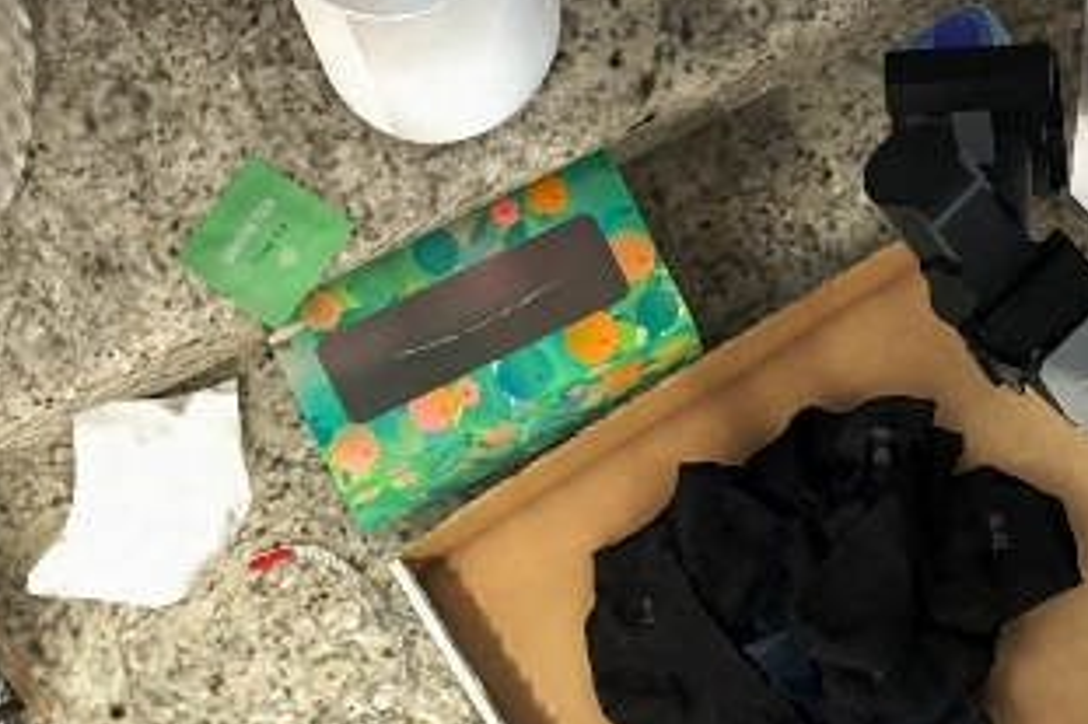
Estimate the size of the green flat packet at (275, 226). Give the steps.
Real size ~ 7.5 cm
Edge pixels: (227, 296), (302, 188)
Size in the image = sqrt((302 - 227)**2 + (296 - 188)**2) = 131 px
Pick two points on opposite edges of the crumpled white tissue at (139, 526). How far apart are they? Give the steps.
Real size ~ 11.7 cm
Edge pixels: (139, 403), (139, 605)
Size in the image = 605 - 403 = 202 px
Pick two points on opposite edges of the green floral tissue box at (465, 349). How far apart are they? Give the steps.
Real size ~ 21.9 cm
Edge pixels: (311, 427), (656, 254)
Size in the image = sqrt((656 - 311)**2 + (427 - 254)**2) = 386 px
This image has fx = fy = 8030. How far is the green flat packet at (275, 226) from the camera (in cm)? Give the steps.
Distance from the camera = focal length * real size / size in the image = 8030 * 7.5 / 131 = 459.7 cm
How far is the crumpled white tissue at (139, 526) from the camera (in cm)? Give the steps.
Distance from the camera = focal length * real size / size in the image = 8030 * 11.7 / 202 = 465.1 cm
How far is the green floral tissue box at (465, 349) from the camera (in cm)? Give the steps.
Distance from the camera = focal length * real size / size in the image = 8030 * 21.9 / 386 = 455.6 cm
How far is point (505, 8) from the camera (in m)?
4.395
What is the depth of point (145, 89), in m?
4.591
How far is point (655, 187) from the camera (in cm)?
468.2
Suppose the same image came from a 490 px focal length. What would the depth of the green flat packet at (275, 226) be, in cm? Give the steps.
Distance from the camera = focal length * real size / size in the image = 490 * 7.5 / 131 = 28.1 cm
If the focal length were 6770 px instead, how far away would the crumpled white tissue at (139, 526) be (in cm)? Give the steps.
Distance from the camera = focal length * real size / size in the image = 6770 * 11.7 / 202 = 392.1 cm
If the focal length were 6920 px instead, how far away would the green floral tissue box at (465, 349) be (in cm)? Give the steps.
Distance from the camera = focal length * real size / size in the image = 6920 * 21.9 / 386 = 392.6 cm
